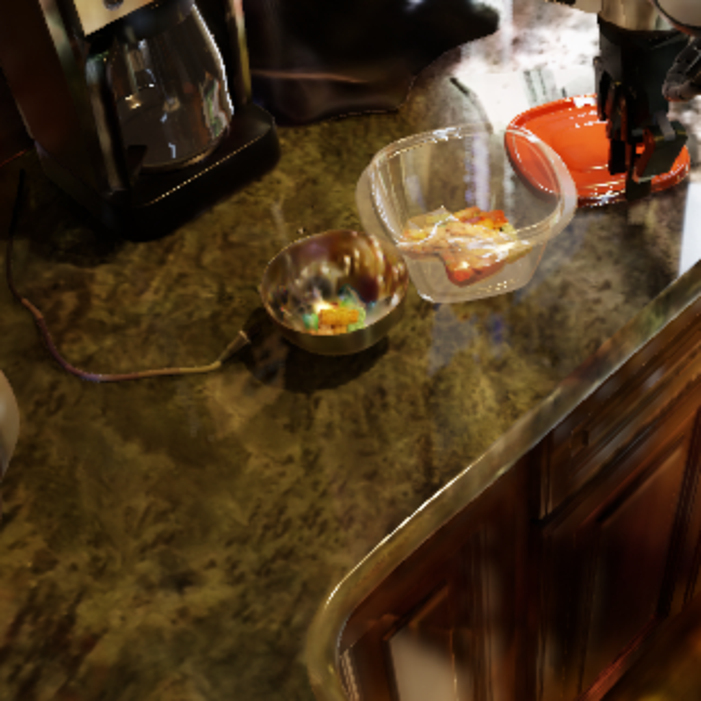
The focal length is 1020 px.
what depth is the shiny bowl at x=358, y=278 at
Use centimetres. No need to be exact. Digits only.
Answer: 88
what depth is the power cord at x=236, y=349 at
Use centimetres. No need to be exact. Digits only.
Answer: 84
How far would I have to move to get from the clear plastic container at x=470, y=178 to the shiny bowl at x=358, y=278 in a straight line? Use centimetres. No need to be exact. Digits only.
Answer: 14
What's the camera depth reading for the clear plastic container at x=470, y=178? Use centimetres. No need to be exact. Digits only.
Answer: 92
If I'm looking through this camera, how far away is the spot at x=405, y=567? Use centimetres. No need to be exact. Digits only.
Answer: 79
What distance separates the spot at x=31, y=20 from the camera? Use centimetres. No need to be exact. Digits only.
Answer: 83
